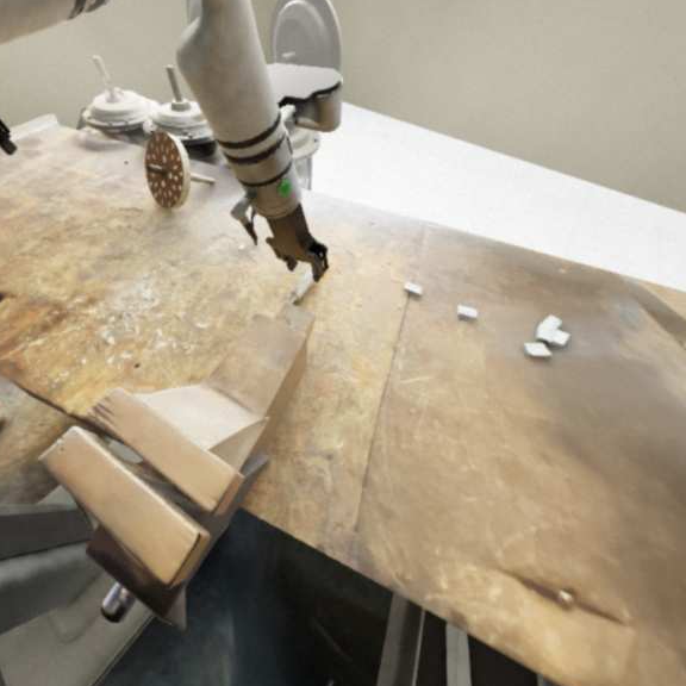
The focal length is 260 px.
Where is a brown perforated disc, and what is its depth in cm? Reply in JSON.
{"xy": [161, 176], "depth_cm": 50.0}
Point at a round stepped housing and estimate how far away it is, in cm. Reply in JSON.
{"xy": [113, 117], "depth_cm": 67.1}
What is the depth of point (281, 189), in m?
0.245
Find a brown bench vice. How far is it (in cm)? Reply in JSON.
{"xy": [193, 436], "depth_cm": 17.7}
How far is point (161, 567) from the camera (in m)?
0.134
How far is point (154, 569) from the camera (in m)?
0.134
